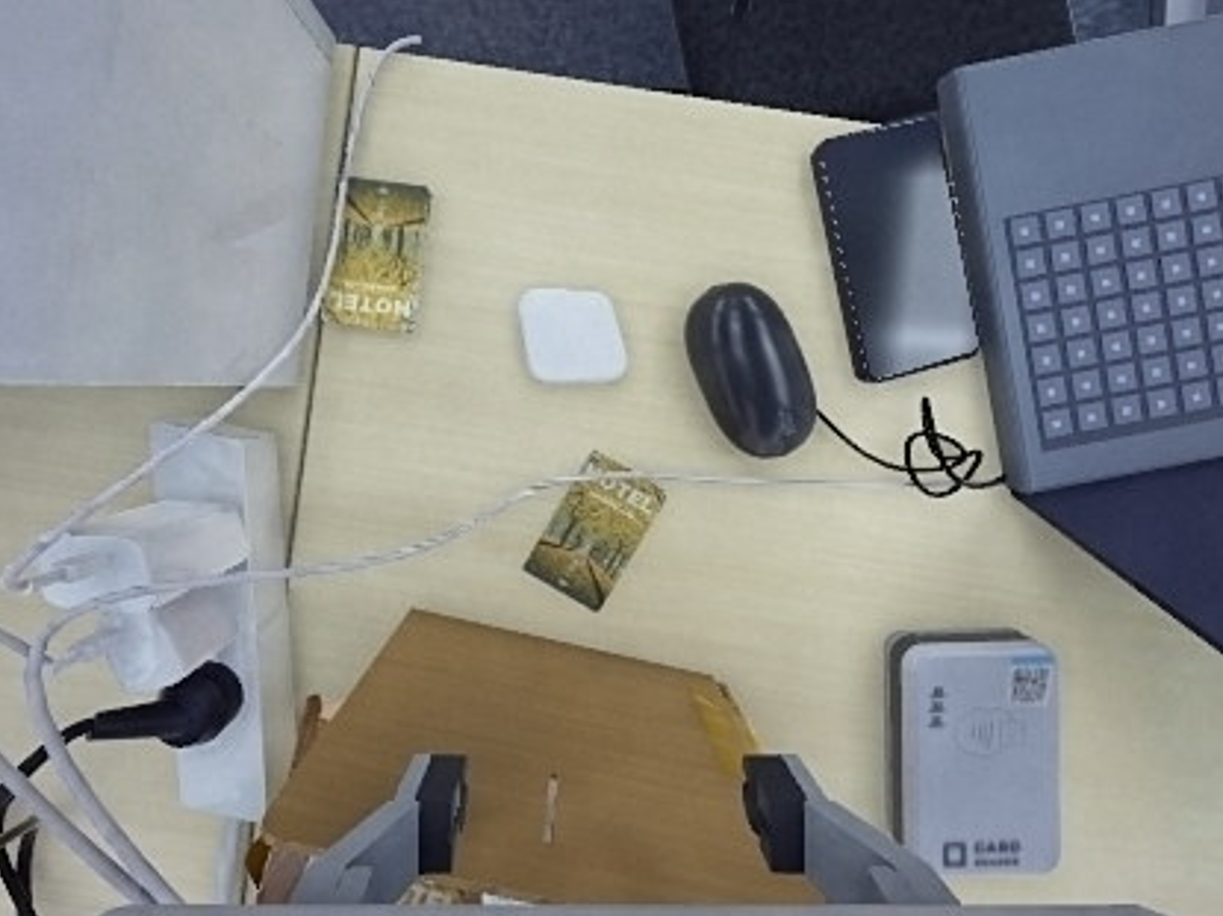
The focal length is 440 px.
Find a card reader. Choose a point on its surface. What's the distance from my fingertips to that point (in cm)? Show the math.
Where the fingertips would meet: at (604, 772), depth ~ 12.7 cm
Card reader: at (973, 793), depth ~ 24.8 cm
Ahead = object depth - fingertip depth = 24.8 - 12.7 = 12.1 cm
Right of the fingertips ~ 21.7 cm
Down from the fingertips ~ 11.3 cm
Straight-line distance = sqrt(ahead**2 + right**2 + down**2) = sqrt(12.1**2 + 21.7**2 + 11.3**2) = 27.3 cm
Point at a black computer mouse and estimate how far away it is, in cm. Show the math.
Pixel: (752, 378)
Opposite edges: (716, 286), (784, 456)
Apparent span = sqrt((784 - 716)**2 + (456 - 286)**2) = 183 px
Actual span ~ 10.2 cm
Distance from the camera = focal length * actual span / apparent span = 440 * 10.2 / 183 = 24.5 cm
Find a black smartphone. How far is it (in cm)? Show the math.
Pixel: (906, 204)
Opposite edges: (872, 130), (920, 370)
Apparent span = sqrt((920 - 872)**2 + (370 - 130)**2) = 245 px
Actual span ~ 14.0 cm
Distance from the camera = focal length * actual span / apparent span = 440 * 14.0 / 245 = 25.1 cm
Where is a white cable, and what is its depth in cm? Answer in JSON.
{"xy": [16, 781], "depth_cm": 14.2}
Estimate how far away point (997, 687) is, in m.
0.246
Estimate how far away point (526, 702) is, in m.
0.213
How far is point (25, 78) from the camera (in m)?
0.125
